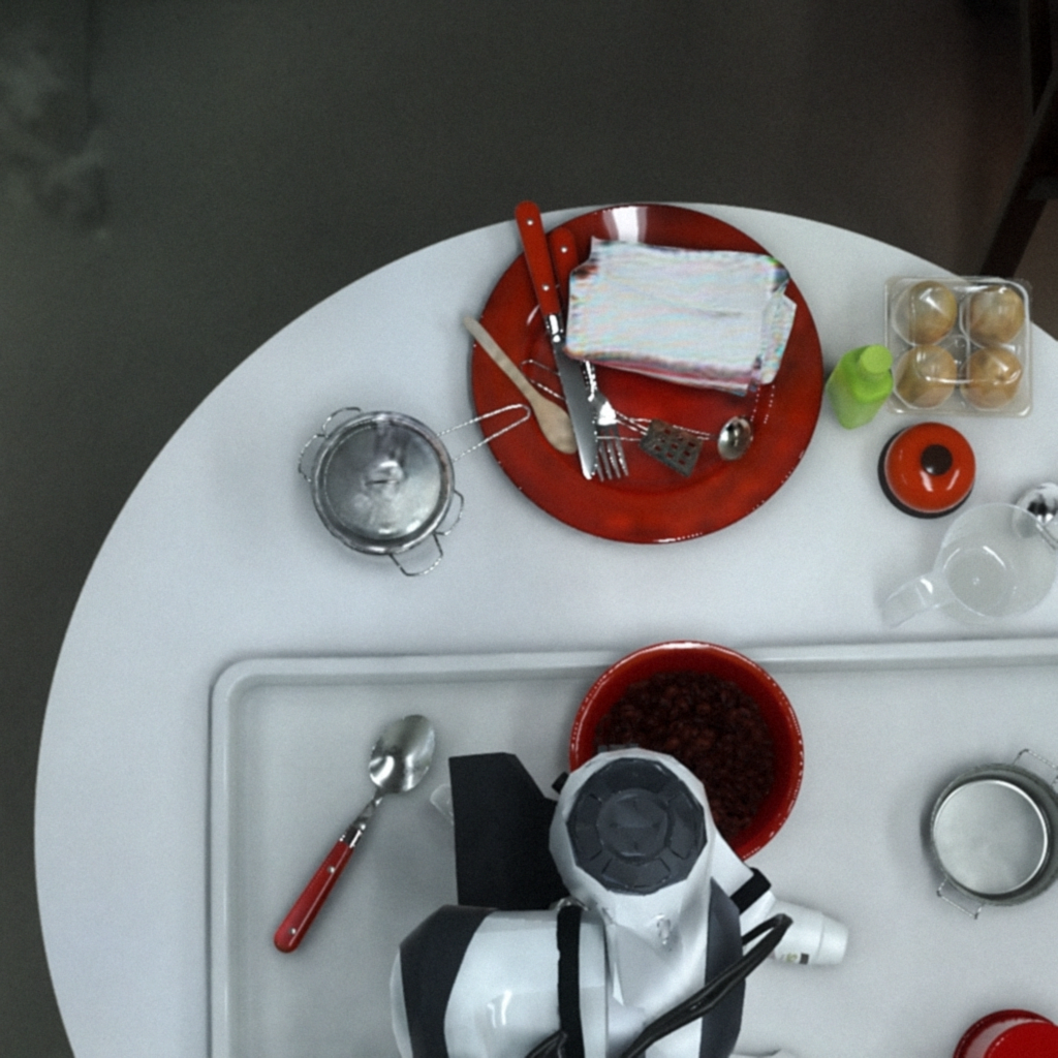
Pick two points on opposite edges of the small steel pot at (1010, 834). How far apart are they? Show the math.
Actual size ≈ 9.9 cm
Edges: (992, 763), (992, 906)
Size in pixels = 906 - 763 = 143 px
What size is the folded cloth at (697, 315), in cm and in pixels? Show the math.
Actual size ≈ 16.4 cm
Edges: (569, 293), (790, 331)
Size in pixels = √((790 - 569)² + (331 - 293)²) = 224 px
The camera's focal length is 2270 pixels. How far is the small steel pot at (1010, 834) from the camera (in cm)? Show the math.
Depth = focal length · actual size / size in pixels = 2270 · 9.9 / 143 = 157.2 cm
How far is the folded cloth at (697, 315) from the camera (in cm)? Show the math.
Depth = focal length · actual size / size in pixels = 2270 · 16.4 / 224 = 166.2 cm
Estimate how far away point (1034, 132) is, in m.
2.030
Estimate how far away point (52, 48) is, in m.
2.512
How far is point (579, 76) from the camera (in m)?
2.508
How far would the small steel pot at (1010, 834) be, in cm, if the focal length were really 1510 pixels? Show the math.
Depth = focal length · actual size / size in pixels = 1510 · 9.9 / 143 = 104.5 cm
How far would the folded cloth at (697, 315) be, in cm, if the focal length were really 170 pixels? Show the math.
Depth = focal length · actual size / size in pixels = 170 · 16.4 / 224 = 12.4 cm
